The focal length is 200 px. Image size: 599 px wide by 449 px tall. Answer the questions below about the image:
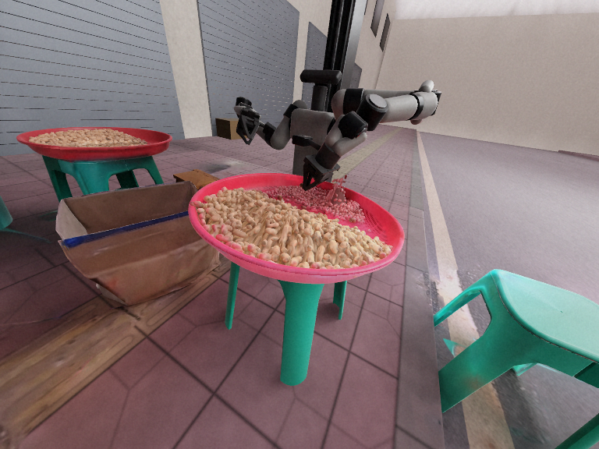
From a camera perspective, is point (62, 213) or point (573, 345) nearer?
point (573, 345)

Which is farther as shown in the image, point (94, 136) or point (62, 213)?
point (94, 136)

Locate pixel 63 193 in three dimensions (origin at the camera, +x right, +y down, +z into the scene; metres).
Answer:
(-1.133, -0.148, 0.939)

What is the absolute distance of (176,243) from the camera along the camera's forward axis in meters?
0.75

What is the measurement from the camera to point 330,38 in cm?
79.6

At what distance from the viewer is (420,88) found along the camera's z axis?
1.775ft

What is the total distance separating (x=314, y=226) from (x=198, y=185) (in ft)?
3.54

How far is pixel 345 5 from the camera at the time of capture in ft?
2.43

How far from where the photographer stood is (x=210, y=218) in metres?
0.43

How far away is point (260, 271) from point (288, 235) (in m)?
0.08

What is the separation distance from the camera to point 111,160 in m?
0.81

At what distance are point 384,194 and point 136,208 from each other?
2.04 metres

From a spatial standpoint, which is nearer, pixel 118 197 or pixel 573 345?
pixel 573 345

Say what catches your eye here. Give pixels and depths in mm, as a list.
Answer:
- brown cardboard box (152, 247): 695 mm
- red basket (378, 220): 575 mm
- green plastic stool (550, 314): 518 mm

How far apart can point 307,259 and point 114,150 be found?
939 millimetres

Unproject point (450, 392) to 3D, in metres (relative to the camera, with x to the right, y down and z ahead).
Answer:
(0.481, 0.536, 0.623)

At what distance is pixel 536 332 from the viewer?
46.7 cm

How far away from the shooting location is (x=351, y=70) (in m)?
0.87
